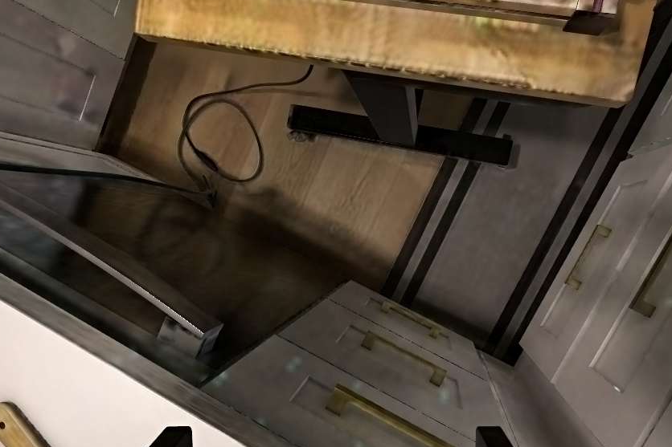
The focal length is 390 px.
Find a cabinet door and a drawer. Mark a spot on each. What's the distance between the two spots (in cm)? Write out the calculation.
Cabinet door: pixel (43, 80), depth ~ 98.1 cm
Drawer: pixel (460, 357), depth ~ 84.3 cm
Gap across the image ~ 121.1 cm
Depth gap = 98.1 - 84.3 = 13.8 cm
Distance = sqrt(gap across the image**2 + depth gap**2) = sqrt(121.1**2 + 13.8**2) = 121.9 cm
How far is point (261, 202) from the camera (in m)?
1.25
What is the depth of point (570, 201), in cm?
108.6
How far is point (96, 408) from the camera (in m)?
0.32
